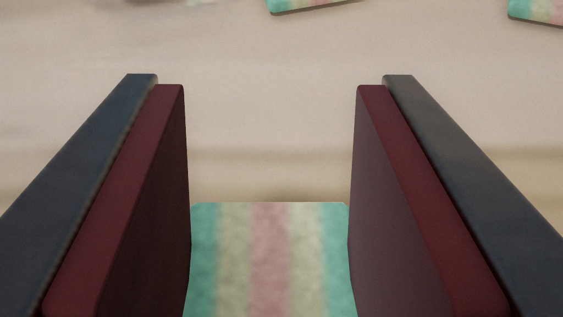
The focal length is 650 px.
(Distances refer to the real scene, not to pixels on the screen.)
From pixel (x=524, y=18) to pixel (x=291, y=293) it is three inches.
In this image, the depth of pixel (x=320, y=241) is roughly three inches.
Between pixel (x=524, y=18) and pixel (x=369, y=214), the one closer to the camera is pixel (x=369, y=214).
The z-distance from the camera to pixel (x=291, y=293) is three inches.
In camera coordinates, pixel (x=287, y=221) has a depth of three inches.
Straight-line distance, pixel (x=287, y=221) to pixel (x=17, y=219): two inches.
